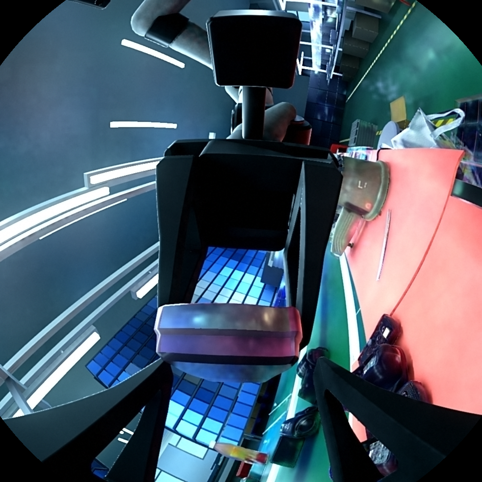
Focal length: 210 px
closer to TCP (the silver tweezers at (386, 233)/point (385, 371)) - Point (385, 371)
fingertip-to-point (206, 148) distance - 10.8 cm
point (245, 140) height off gripper centerline, wrist view - Up 10.4 cm
end effector advance needed to reach point (245, 140) - 5.1 cm
